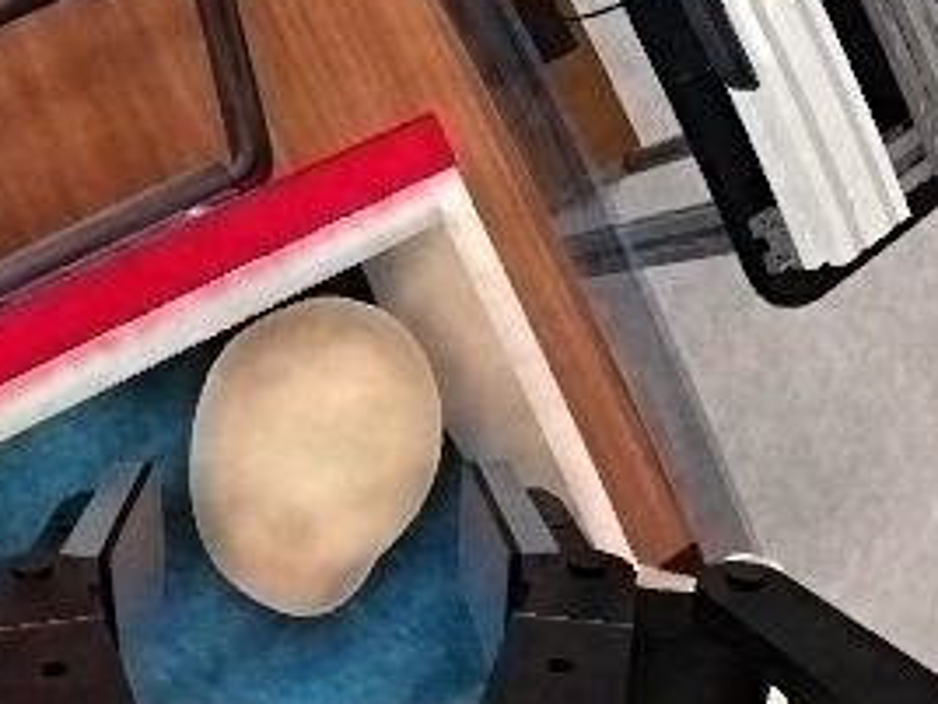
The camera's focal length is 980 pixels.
Query: What's the depth to the red fronted drawer at (271, 250)? [cm] Round it.
Result: around 14 cm
Query: Measure the width of the potato from the image. [cm] Round it.
Result: around 4 cm
Query: Range to the potato? [cm] Round it.
Result: around 15 cm
